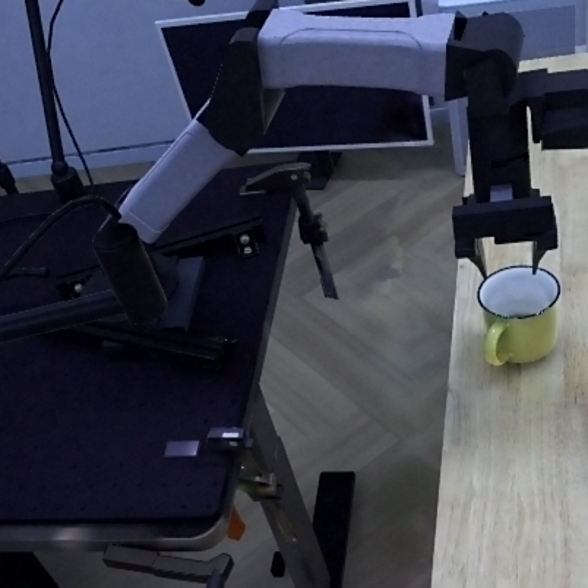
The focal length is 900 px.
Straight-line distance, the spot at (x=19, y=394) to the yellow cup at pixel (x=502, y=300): sixty-three centimetres.
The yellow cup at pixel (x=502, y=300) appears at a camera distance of one hundred fifteen centimetres.
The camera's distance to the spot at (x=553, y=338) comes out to one hundred eleven centimetres.
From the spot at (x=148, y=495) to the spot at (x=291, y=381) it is one hundred twenty-one centimetres.
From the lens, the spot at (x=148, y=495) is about ninety-seven centimetres away.
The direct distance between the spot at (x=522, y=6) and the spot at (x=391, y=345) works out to eighty-eight centimetres.
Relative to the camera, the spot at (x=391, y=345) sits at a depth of two hundred nineteen centimetres.
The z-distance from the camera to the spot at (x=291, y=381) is two hundred eighteen centimetres.
